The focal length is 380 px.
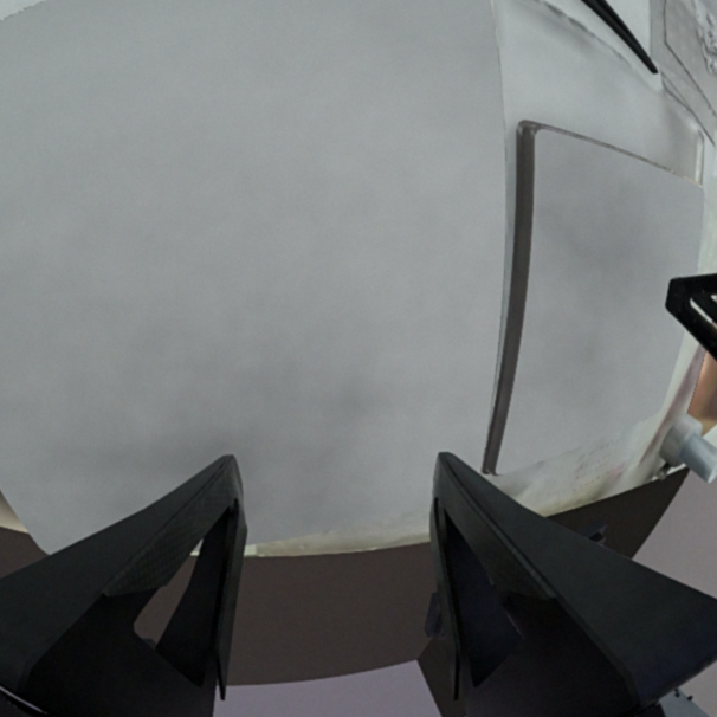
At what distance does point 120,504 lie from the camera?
117 millimetres

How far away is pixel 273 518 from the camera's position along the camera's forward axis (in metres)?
0.14

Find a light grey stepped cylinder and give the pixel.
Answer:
(678, 449)

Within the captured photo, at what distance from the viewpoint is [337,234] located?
10.2 cm

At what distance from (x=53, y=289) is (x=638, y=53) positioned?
341 mm

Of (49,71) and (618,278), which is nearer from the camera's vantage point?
(49,71)

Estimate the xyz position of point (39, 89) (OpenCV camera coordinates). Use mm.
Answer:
(-90, -76, 59)

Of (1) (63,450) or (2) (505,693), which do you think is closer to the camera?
(2) (505,693)

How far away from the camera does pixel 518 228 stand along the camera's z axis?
0.17 metres

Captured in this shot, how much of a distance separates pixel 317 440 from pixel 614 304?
206 mm

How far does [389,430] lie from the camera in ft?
0.44

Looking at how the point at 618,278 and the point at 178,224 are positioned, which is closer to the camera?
the point at 178,224

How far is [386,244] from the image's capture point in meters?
0.11

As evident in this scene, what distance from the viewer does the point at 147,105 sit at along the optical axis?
0.07 metres

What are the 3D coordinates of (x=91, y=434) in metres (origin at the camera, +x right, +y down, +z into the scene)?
(-0.091, 0.026, 0.104)

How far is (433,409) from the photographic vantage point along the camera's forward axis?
13.6cm

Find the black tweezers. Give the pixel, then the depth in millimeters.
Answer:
(607, 11), 127 millimeters

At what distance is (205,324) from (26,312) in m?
0.06

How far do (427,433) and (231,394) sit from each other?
0.242 feet
